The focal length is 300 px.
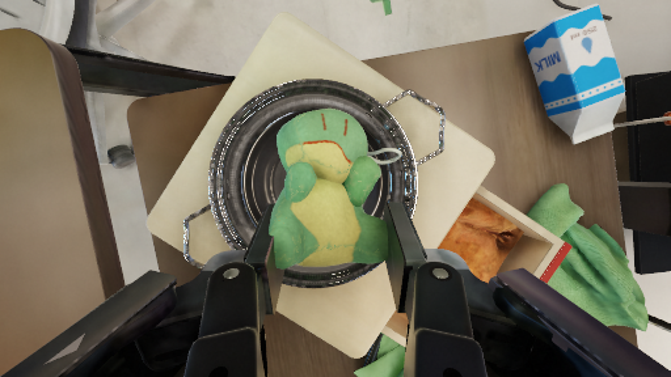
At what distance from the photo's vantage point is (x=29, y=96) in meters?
0.149

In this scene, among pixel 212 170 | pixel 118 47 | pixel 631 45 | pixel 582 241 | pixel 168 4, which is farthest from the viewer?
pixel 631 45

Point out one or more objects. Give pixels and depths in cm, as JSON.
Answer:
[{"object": "green plush toy", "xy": [311, 195], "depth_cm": 10.9}]

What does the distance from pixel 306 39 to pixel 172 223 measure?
0.129 meters

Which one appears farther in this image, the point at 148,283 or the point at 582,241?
the point at 582,241

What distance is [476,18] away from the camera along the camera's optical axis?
98.0 centimetres

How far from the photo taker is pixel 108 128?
955 millimetres

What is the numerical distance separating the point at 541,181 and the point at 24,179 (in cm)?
38.1

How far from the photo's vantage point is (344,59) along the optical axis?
168 millimetres

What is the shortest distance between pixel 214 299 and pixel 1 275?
0.553 ft

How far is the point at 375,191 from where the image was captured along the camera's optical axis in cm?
17.2

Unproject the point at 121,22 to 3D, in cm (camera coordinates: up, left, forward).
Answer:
(44.4, 57.4, 79.8)

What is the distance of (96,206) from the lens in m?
0.159

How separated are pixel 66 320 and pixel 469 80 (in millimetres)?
340

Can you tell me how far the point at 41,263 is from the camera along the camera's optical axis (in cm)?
15.4

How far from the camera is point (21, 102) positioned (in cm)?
14.9

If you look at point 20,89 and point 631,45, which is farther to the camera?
point 631,45

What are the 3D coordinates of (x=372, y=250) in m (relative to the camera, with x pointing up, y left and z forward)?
(-0.023, -0.014, 0.111)
